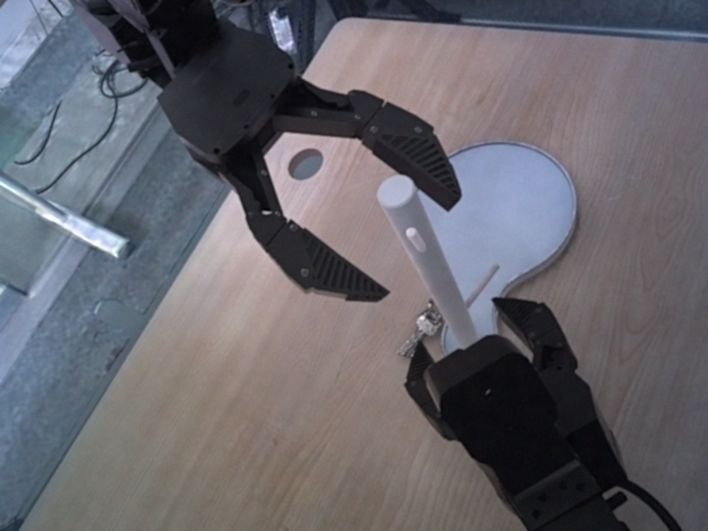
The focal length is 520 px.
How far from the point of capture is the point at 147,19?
0.28m

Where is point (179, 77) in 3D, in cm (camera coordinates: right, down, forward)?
(-10.2, -11.0, 30.5)

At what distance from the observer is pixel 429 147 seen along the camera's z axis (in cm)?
32.5

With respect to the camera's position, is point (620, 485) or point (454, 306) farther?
point (454, 306)

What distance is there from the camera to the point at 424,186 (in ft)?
1.10

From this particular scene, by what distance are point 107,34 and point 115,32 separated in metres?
0.01

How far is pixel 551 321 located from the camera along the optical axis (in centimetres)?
38.9

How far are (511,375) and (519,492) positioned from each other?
2.58 inches

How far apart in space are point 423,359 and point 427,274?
120mm

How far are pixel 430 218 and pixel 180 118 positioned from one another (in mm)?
317

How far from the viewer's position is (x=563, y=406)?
30.1 centimetres

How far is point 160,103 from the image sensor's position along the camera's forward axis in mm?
301

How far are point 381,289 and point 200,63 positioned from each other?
17.1 centimetres

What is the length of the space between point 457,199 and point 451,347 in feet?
0.68

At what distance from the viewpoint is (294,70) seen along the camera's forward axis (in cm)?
31.1

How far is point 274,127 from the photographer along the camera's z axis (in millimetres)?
339

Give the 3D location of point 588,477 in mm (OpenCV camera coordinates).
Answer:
(112, 101, 247)

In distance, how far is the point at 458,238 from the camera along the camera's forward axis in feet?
1.75

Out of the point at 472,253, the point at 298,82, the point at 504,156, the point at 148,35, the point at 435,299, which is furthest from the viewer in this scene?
the point at 504,156

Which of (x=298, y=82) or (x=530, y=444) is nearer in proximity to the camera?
(x=530, y=444)

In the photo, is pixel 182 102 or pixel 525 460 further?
pixel 182 102

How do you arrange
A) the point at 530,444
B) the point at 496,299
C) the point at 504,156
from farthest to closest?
the point at 504,156, the point at 496,299, the point at 530,444

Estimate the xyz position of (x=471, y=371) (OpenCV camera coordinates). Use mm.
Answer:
(54, 49, 240)
